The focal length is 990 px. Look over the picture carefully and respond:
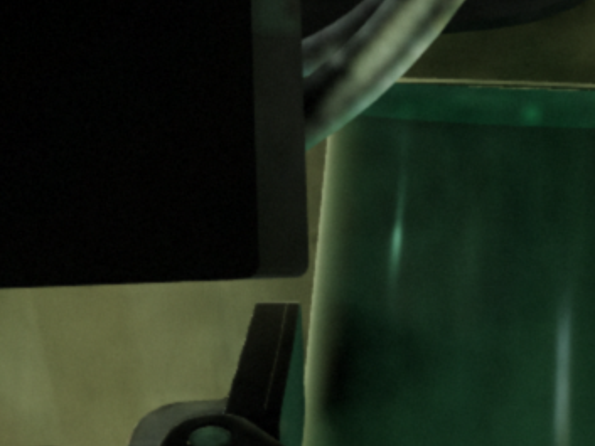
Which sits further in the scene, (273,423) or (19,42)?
(273,423)

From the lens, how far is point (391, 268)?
0.14m

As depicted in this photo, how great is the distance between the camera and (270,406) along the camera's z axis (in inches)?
4.78

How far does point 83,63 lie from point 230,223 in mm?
17

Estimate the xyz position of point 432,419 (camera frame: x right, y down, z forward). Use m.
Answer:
(0.019, 0.028, 0.139)

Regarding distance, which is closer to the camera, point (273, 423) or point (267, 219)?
point (267, 219)

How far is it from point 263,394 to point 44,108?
0.193 feet

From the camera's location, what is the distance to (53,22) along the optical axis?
0.08 meters

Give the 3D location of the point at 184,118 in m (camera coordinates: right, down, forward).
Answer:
(-0.008, -0.008, 0.073)

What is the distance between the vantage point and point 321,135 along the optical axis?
8.5cm

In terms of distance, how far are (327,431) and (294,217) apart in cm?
8.2

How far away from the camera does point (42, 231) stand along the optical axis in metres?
0.08

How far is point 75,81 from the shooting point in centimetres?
7.6

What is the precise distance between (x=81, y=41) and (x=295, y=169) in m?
0.02

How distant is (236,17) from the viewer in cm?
7.2

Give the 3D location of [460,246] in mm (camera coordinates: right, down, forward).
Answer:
(23, 3, 135)

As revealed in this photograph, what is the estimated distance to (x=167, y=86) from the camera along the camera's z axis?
0.07m

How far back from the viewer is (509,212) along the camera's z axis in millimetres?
132
